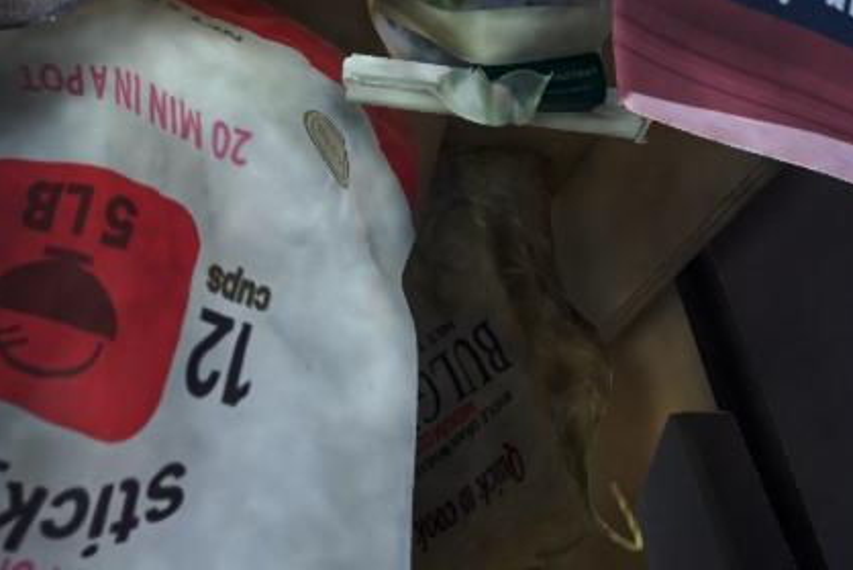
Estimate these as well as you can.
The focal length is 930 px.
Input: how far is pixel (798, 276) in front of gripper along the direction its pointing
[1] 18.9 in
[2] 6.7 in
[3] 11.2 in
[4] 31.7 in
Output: [2]
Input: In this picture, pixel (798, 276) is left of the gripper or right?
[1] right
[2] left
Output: [1]
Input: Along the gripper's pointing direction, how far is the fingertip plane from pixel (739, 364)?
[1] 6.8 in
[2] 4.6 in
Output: [1]
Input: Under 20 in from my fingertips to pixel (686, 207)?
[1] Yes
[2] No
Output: [1]
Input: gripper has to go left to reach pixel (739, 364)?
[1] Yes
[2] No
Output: [2]
